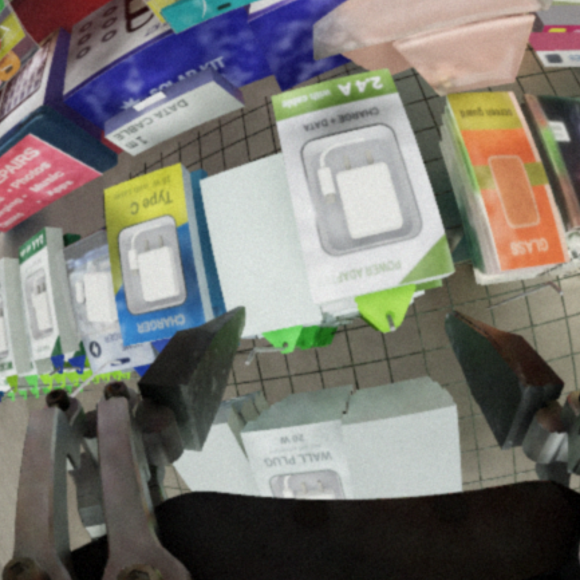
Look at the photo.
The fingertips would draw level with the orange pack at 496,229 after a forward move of 144 millimeters.
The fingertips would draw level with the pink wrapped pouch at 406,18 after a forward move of 193 millimeters.
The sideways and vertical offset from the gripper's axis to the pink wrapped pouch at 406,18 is 63 millimeters to the right and 195 millimeters up.
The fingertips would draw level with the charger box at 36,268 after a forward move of 220 millimeters.
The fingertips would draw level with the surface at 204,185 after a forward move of 220 millimeters.
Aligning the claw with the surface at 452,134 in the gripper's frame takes 117 millimeters to the right and 90 millimeters up.
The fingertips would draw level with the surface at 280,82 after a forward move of 332 millimeters.
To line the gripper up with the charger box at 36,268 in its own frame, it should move 380 millimeters to the left and 43 millimeters down.
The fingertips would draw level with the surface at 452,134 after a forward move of 231 millimeters.
